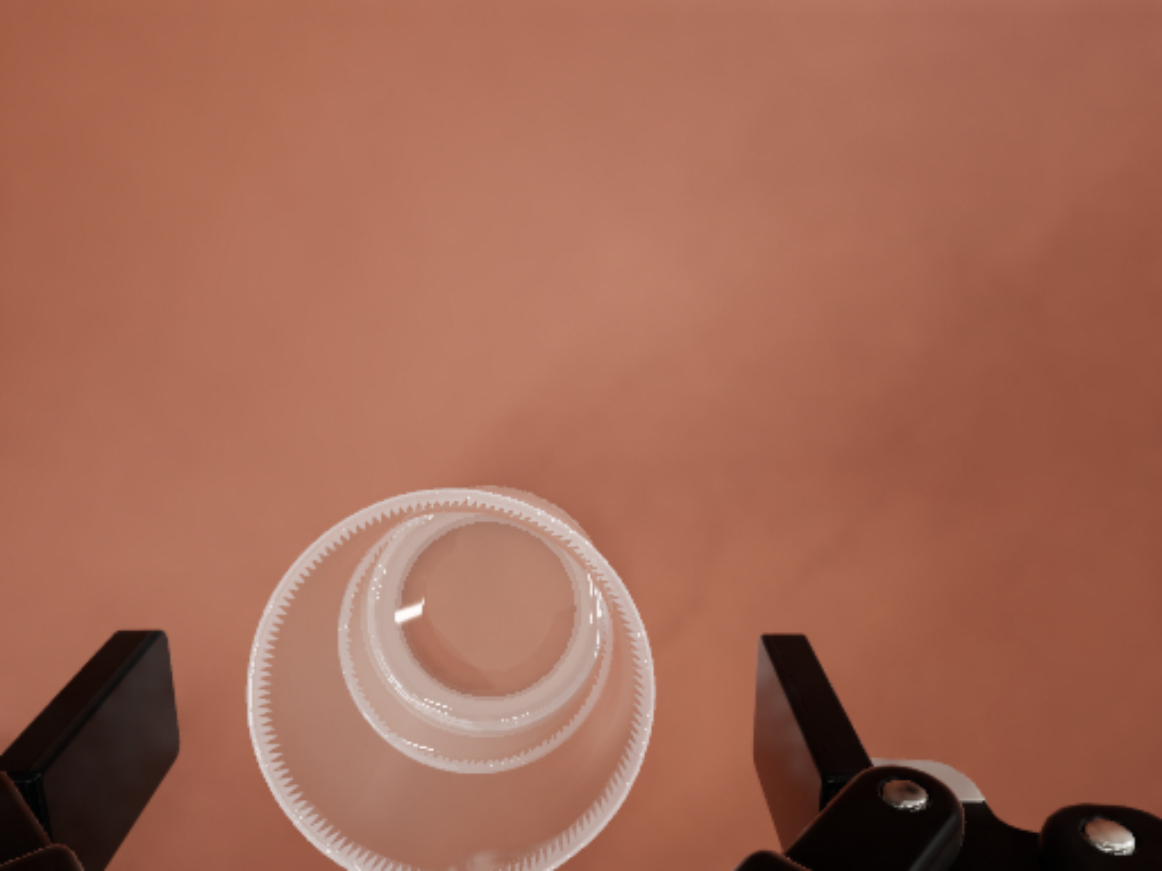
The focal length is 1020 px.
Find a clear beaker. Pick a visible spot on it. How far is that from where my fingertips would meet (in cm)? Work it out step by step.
Where the fingertips would meet: pixel (471, 648), depth ~ 16.5 cm
Clear beaker: pixel (420, 618), depth ~ 18.9 cm
Ahead = object depth - fingertip depth = 18.9 - 16.5 = 2.4 cm
Right of the fingertips ~ -1.2 cm
Down from the fingertips ~ -0.1 cm
Straight-line distance = sqrt(ahead**2 + right**2 + down**2) = sqrt(2.4**2 + (-1.2)**2 + (-0.1)**2) = 2.7 cm
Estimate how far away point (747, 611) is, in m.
0.218
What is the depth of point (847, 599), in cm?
21.9
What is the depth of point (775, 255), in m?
0.219
